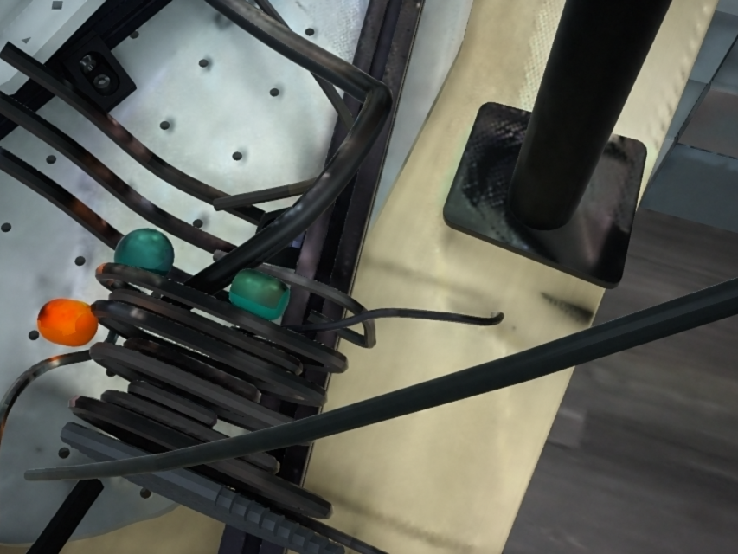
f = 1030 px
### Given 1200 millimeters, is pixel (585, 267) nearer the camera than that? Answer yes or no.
Yes

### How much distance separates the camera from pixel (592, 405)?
About 1364 millimeters

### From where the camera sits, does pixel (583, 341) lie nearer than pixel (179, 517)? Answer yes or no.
Yes

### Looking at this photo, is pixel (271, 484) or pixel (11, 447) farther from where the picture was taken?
Pixel (11, 447)

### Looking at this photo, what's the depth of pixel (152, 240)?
About 391 millimeters

